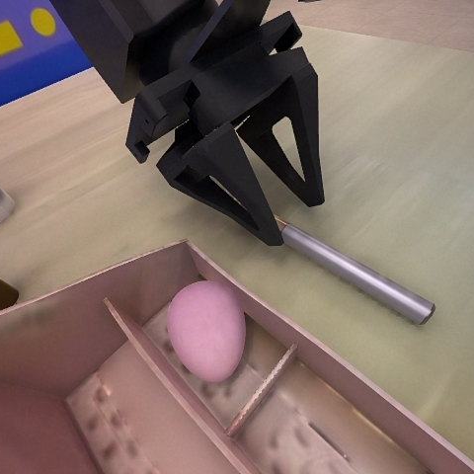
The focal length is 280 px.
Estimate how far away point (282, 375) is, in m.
0.14
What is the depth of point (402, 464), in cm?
11.6
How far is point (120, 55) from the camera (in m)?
0.13
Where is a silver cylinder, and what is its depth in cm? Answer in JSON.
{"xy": [404, 299], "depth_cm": 14.7}
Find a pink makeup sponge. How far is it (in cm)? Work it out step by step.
Location: (215, 323)
Edge pixels: (206, 280), (206, 380)
Size in pixels = 380 − 280 = 100 px
Physical size ≈ 4.7 cm
Depth = focal length × physical size ÷ size in pixels = 280 × 4.7 ÷ 100 = 13.2 cm
